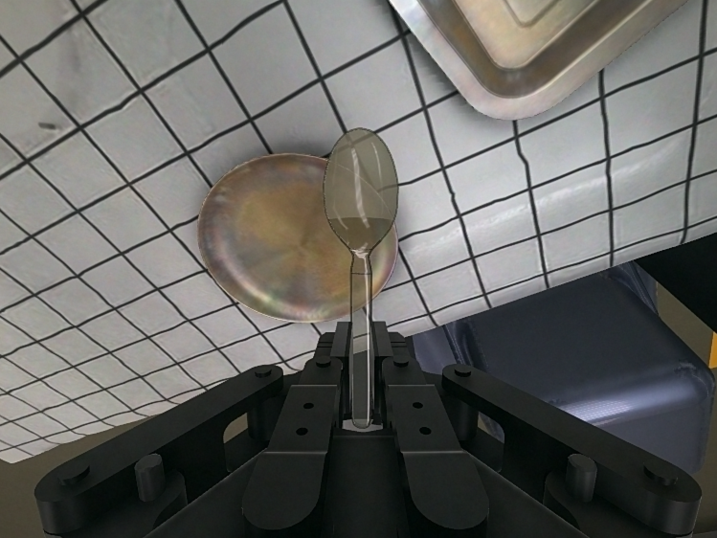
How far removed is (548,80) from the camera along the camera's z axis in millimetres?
177

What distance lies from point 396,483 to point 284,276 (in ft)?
0.693

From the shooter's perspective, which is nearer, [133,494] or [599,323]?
[133,494]

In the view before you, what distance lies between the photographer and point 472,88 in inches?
6.97

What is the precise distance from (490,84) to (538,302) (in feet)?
1.118

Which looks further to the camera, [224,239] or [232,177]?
[224,239]

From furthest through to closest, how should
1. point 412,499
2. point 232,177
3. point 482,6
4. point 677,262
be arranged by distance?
point 677,262
point 232,177
point 482,6
point 412,499

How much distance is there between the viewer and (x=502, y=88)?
0.593 ft

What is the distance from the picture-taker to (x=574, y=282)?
442mm

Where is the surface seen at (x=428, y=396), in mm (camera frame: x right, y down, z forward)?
(17, 31, 86)

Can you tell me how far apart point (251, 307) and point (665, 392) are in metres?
0.377

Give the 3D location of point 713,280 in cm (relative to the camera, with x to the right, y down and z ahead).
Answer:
(39.5, 1.4, 39.3)

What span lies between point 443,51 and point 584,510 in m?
0.180

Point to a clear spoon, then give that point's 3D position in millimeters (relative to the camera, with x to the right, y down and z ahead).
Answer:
[355, 222], at (-1, -19, 144)

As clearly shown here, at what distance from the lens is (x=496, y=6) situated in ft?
0.556

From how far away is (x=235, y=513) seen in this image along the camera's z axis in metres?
0.061

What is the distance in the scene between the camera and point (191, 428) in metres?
0.082

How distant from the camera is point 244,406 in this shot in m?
0.094
